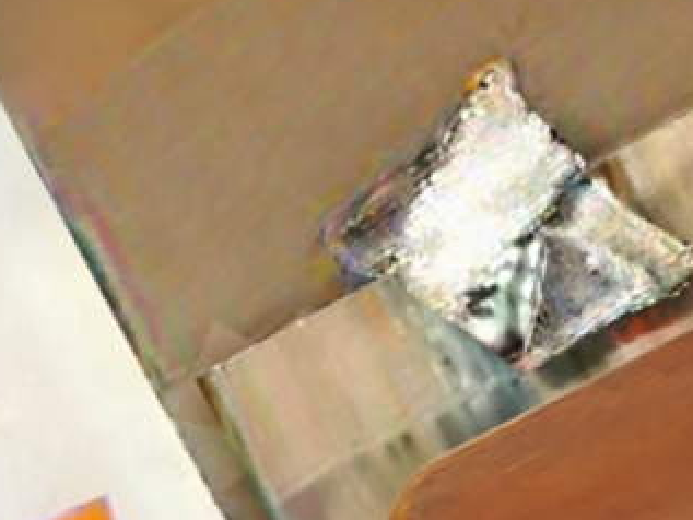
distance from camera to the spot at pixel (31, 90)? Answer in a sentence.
I'd estimate 783mm.
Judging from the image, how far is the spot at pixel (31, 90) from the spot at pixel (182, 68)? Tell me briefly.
Approximately 29mm.
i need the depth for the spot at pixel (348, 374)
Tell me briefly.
807mm from the camera.
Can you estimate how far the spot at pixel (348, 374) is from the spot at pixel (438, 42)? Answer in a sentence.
I get 68mm.
